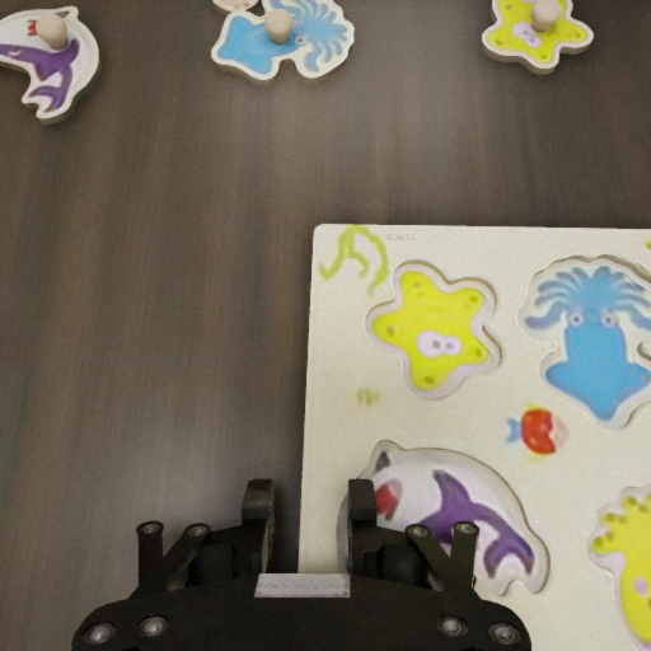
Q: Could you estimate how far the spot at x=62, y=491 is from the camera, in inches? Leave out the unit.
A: 7.6
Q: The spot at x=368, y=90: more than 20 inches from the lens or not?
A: No.
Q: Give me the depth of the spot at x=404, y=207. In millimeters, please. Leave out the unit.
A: 232
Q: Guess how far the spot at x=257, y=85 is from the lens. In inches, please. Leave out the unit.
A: 10.0
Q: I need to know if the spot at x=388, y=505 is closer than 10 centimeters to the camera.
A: No.
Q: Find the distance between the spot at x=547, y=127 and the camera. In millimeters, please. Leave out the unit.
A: 246
